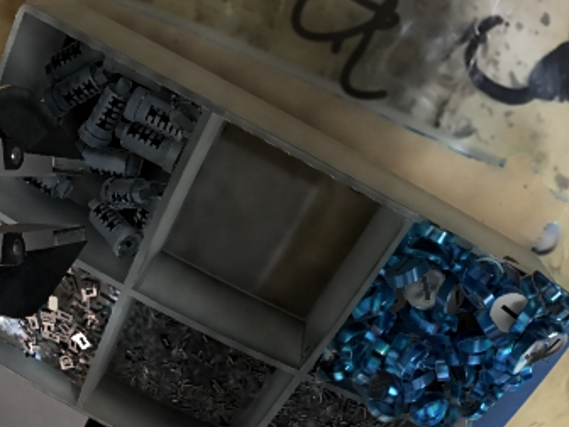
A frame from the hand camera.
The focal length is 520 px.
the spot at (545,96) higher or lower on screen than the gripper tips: higher
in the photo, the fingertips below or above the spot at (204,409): above
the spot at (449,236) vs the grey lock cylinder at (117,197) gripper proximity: the grey lock cylinder at (117,197)
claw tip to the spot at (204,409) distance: 16 centimetres
